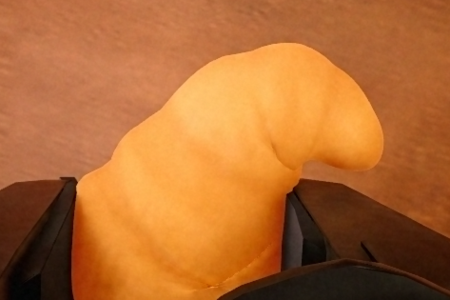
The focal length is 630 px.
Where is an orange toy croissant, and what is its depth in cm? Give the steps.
Location: (221, 175)
Edge pixels: (144, 120), (281, 257)
Span in the image = √((281 - 144)² + (257 - 120)²) = 194 px
Actual span ≈ 3.0 cm
Depth = focal length · actual span / span in the image = 630 · 3.0 / 194 = 9.7 cm
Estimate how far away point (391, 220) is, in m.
0.079
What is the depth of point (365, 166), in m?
0.094
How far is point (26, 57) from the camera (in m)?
0.185
